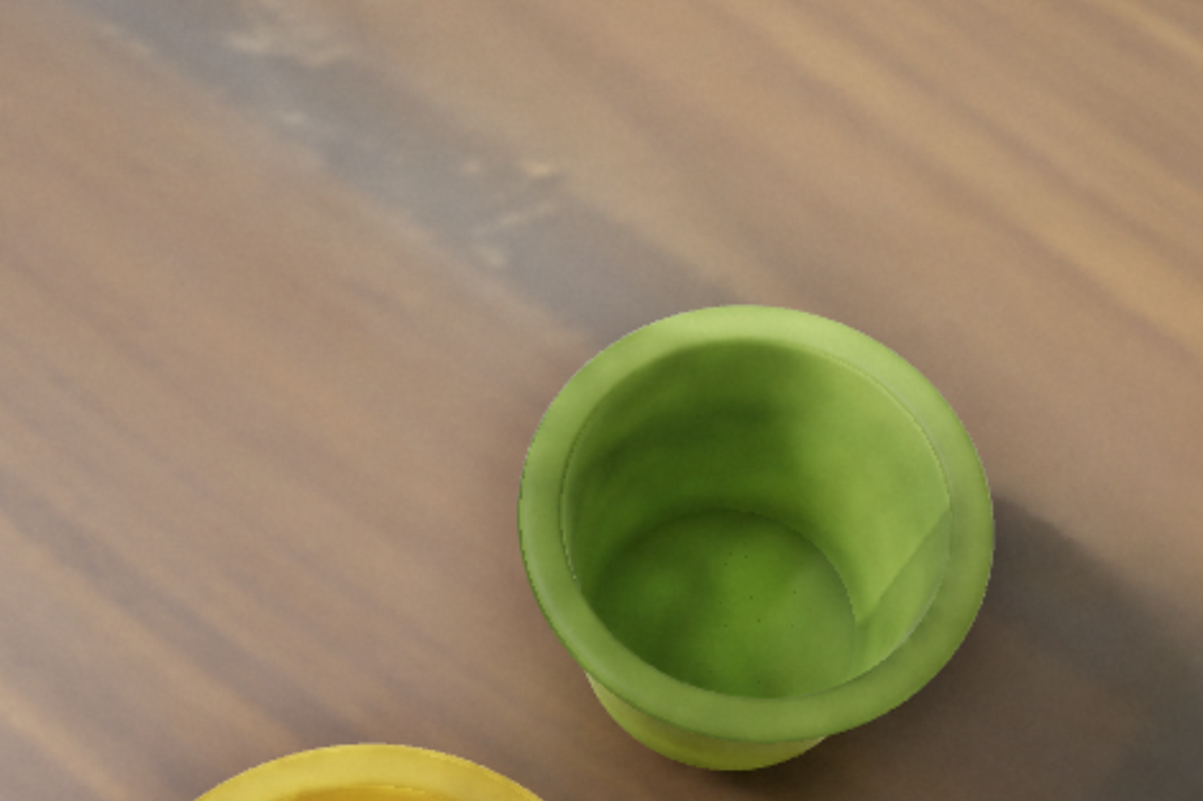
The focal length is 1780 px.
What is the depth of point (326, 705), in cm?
21.8
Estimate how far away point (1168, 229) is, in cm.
24.7
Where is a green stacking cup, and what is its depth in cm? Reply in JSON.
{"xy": [771, 518], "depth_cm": 22.7}
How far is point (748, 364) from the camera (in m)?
0.200
